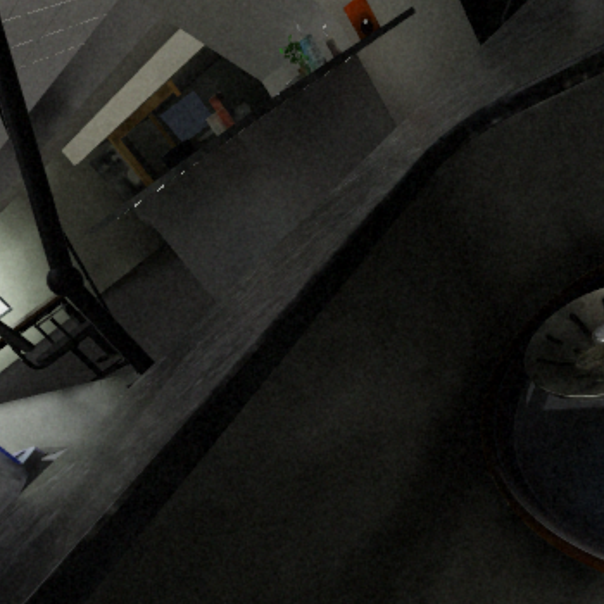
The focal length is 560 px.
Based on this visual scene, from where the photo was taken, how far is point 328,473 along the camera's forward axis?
220 millimetres

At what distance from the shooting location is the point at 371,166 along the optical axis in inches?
14.49

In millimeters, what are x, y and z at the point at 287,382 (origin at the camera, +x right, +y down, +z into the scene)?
(-3, 33, 220)

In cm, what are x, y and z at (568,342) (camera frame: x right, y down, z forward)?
(14.1, 2.2, 26.9)

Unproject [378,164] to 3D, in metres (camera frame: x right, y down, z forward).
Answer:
(0.054, -0.085, 0.358)

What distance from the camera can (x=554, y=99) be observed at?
0.29m

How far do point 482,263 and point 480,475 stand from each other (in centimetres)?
13.2

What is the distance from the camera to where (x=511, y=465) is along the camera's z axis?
0.775ft

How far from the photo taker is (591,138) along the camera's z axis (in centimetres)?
29.4

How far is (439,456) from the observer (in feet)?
0.87

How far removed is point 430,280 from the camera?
29.6 cm

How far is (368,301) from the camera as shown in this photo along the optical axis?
0.26m

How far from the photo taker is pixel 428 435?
263mm

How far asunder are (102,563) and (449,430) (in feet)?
0.58
